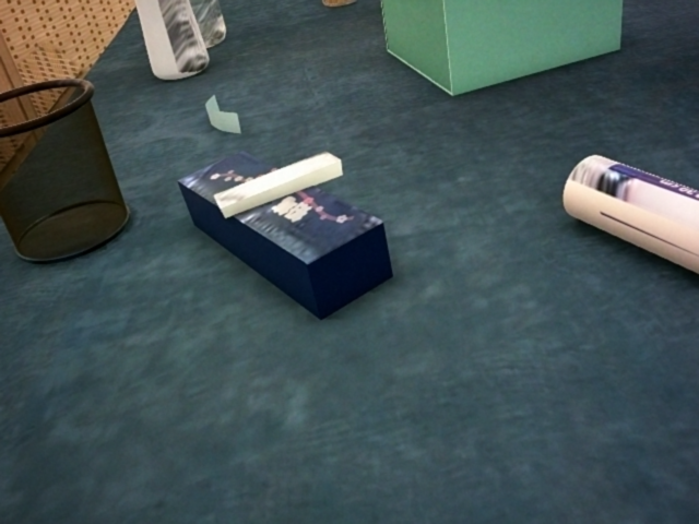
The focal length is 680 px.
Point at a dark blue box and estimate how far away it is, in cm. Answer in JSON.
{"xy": [288, 240], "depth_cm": 36.5}
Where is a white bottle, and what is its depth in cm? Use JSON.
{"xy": [168, 52], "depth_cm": 74.7}
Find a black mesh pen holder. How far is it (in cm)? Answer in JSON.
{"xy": [50, 162], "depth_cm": 42.8}
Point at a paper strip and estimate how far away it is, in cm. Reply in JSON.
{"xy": [228, 121], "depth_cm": 60.3}
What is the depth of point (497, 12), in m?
0.563
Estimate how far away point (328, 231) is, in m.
0.365
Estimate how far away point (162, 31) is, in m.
0.736
